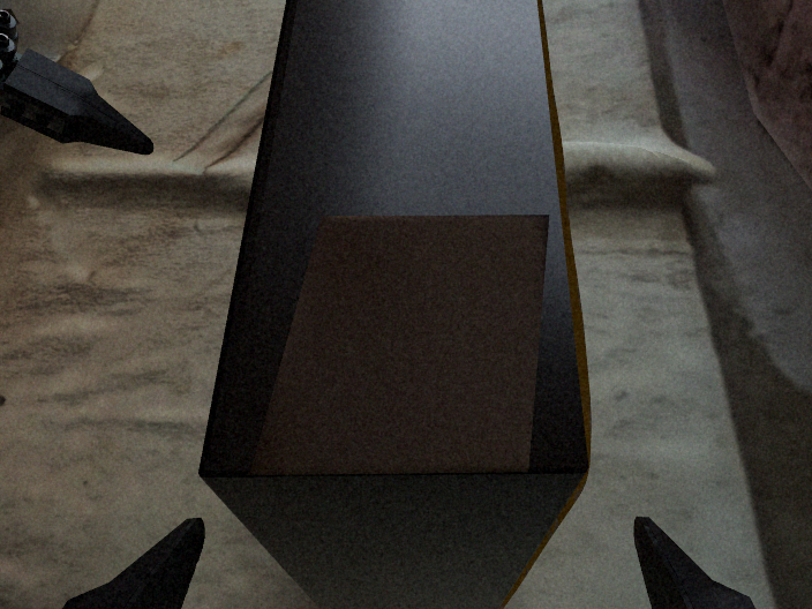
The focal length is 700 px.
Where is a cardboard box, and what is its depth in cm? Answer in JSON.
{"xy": [367, 345], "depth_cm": 17.3}
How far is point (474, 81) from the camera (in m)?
0.222
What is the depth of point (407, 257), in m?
0.187
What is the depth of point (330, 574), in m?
0.238
